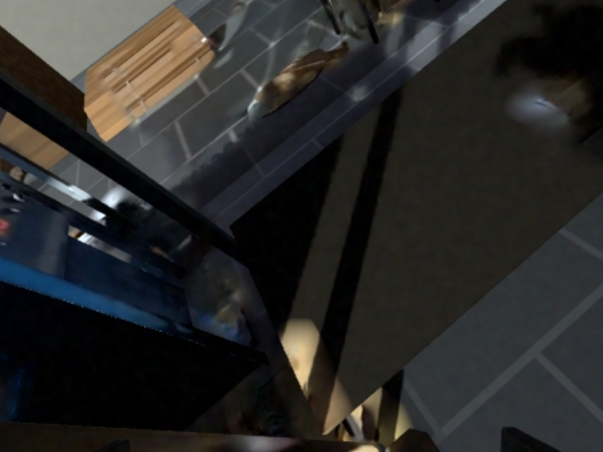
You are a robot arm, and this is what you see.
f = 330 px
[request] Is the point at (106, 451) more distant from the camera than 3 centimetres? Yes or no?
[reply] Yes
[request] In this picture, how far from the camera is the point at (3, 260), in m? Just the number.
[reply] 0.578
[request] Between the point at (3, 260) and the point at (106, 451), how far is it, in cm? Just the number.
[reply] 64.4
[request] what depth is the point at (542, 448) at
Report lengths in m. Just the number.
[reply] 0.067
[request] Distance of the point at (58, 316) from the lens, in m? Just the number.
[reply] 0.671
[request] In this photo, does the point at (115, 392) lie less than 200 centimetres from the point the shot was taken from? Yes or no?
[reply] Yes
